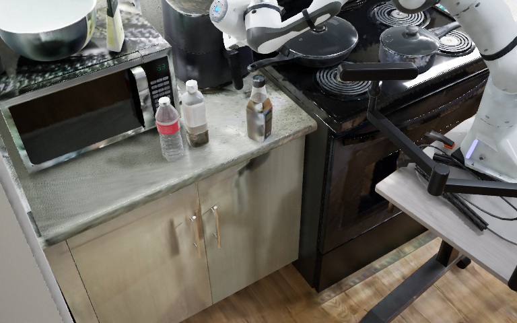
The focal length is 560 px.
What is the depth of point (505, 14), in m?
1.355
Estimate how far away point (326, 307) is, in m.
2.269
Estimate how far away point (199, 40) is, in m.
1.744
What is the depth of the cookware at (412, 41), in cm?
184.4
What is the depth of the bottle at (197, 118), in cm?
160.7
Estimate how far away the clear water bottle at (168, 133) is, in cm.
159.6
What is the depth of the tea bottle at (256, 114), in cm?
163.9
